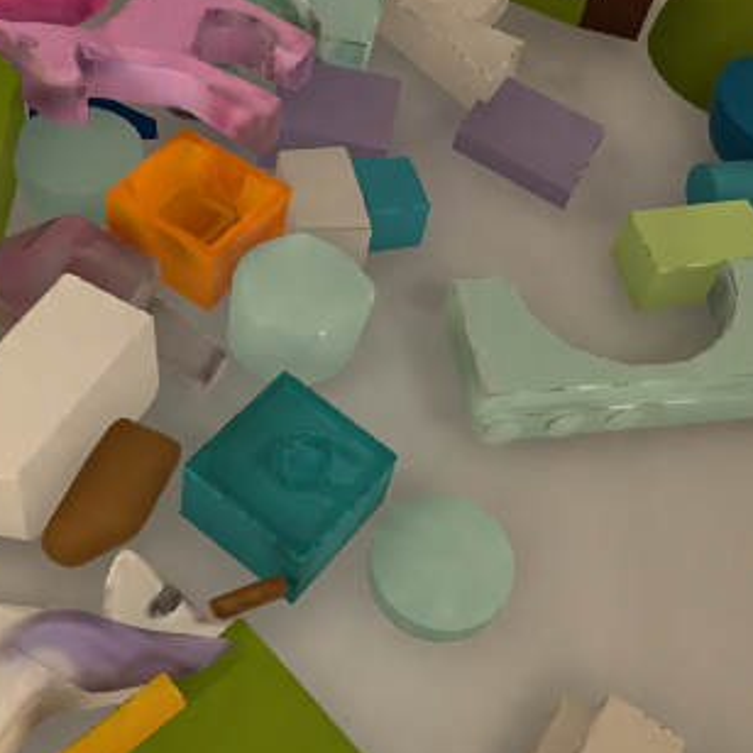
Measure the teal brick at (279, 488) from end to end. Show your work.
Real size ~ 1.9 cm
Edge pixels: (226, 552), (342, 413)
Size in the image = sqrt((342 - 226)**2 + (552 - 413)**2) = 181 px
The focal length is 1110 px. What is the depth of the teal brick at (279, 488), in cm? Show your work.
Depth = focal length * real size / size in the image = 1110 * 1.9 / 181 = 11.7 cm
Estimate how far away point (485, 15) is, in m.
0.182
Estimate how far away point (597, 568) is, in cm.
12.8
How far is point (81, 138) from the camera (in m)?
0.142
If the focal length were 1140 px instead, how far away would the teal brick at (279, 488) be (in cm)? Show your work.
Depth = focal length * real size / size in the image = 1140 * 1.9 / 181 = 12.0 cm
